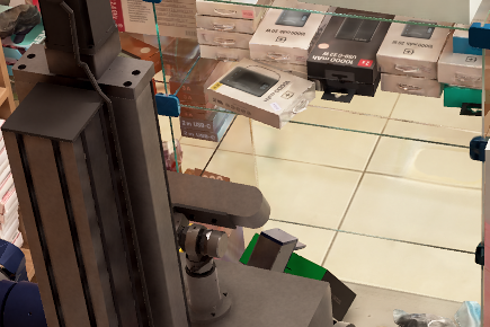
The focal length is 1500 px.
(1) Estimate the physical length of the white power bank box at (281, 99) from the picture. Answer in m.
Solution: approximately 0.14 metres
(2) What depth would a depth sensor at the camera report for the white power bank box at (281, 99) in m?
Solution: approximately 2.27 metres
